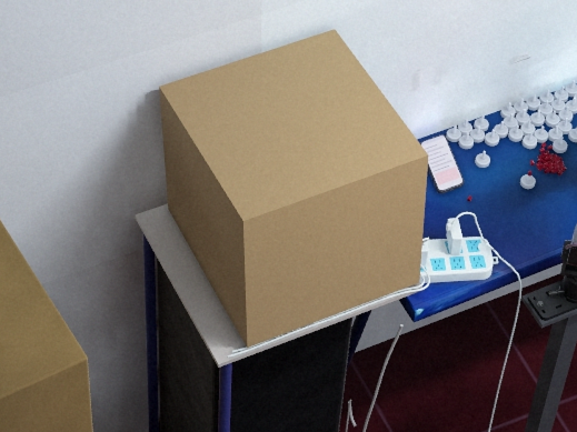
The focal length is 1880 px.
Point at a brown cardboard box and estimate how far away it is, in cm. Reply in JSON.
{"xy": [339, 174], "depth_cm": 346.5}
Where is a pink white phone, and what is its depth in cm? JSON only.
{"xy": [450, 174], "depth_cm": 407.2}
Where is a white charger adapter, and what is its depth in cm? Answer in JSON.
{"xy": [454, 249], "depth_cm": 389.1}
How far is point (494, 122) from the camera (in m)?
4.185
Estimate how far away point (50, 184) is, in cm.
371.2
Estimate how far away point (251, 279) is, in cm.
350.9
